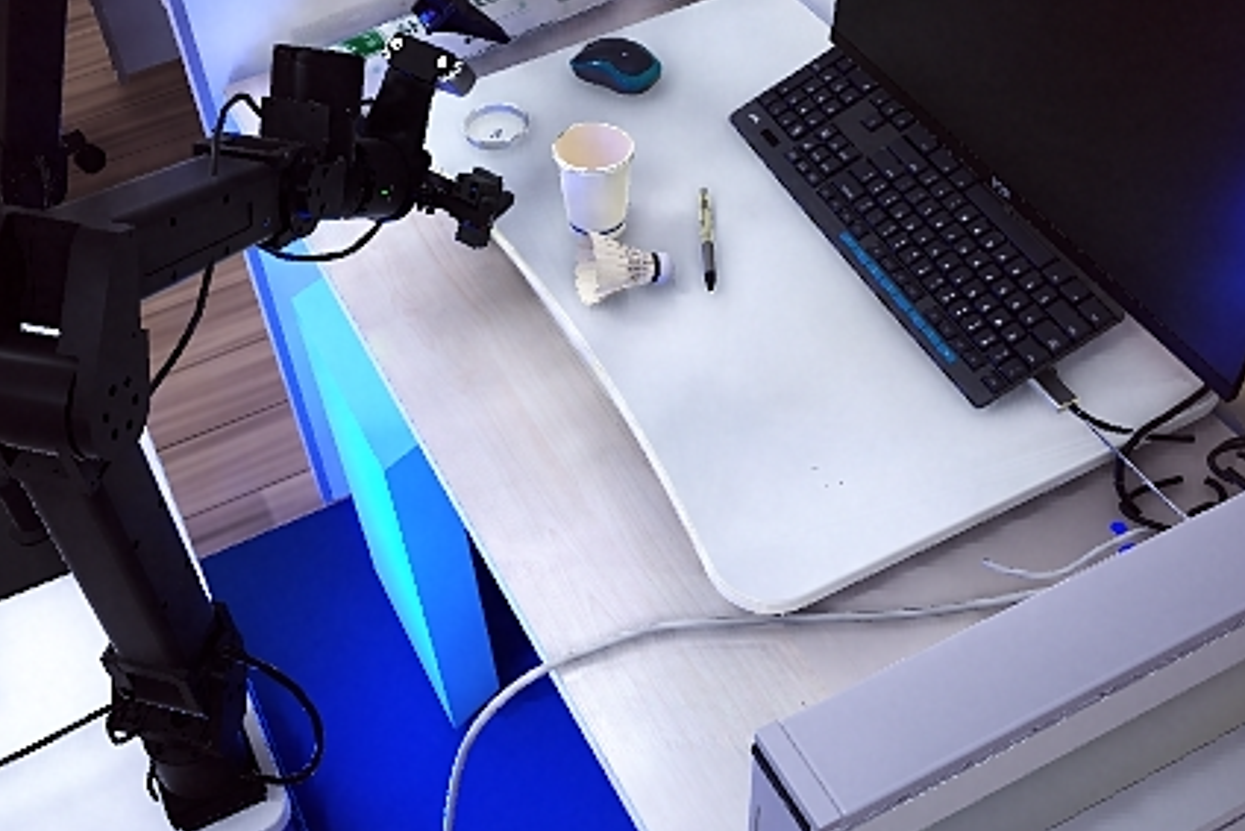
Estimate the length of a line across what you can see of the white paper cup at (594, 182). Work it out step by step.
True size ≈ 5.8 cm
Edge pixels: (561, 182), (627, 182)
Size in pixels = 627 - 561 = 66 px
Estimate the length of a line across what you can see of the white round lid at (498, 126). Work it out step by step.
True size ≈ 6.7 cm
Edge pixels: (461, 126), (527, 126)
Size in pixels = 527 - 461 = 66 px
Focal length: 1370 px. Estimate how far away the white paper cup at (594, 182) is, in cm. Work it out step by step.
Depth = focal length × true size / size in pixels = 1370 × 5.8 / 66 = 120.4 cm
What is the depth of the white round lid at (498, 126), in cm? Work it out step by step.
Depth = focal length × true size / size in pixels = 1370 × 6.7 / 66 = 139.1 cm
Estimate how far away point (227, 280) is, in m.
2.476
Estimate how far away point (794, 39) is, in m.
1.437
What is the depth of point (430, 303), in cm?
130.2
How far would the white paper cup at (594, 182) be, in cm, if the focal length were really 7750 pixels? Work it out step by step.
Depth = focal length × true size / size in pixels = 7750 × 5.8 / 66 = 681.1 cm
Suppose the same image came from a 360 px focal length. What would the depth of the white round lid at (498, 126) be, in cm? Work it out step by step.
Depth = focal length × true size / size in pixels = 360 × 6.7 / 66 = 36.5 cm
